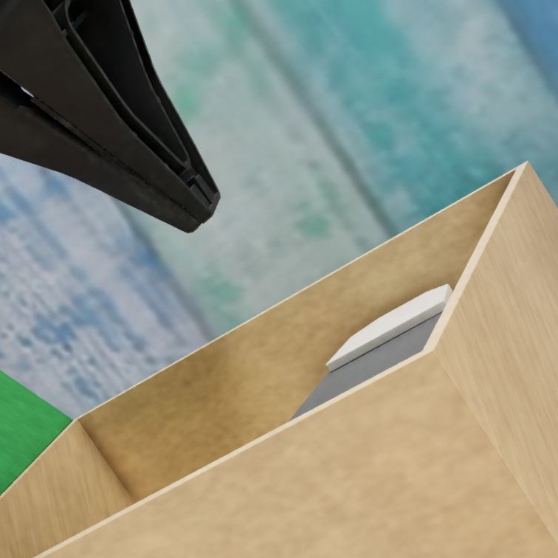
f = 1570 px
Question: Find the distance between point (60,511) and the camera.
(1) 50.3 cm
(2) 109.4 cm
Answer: 1

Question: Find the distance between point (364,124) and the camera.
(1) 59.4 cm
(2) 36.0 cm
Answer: 1

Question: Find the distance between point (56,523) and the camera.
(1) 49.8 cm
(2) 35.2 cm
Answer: 1

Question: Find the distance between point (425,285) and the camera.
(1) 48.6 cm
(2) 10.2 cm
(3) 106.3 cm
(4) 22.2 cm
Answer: 1

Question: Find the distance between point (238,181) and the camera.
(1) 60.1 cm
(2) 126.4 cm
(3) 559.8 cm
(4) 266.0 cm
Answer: 1

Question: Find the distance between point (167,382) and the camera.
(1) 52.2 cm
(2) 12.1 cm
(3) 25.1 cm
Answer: 1

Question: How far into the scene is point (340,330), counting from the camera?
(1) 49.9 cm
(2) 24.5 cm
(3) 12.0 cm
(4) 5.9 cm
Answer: 1

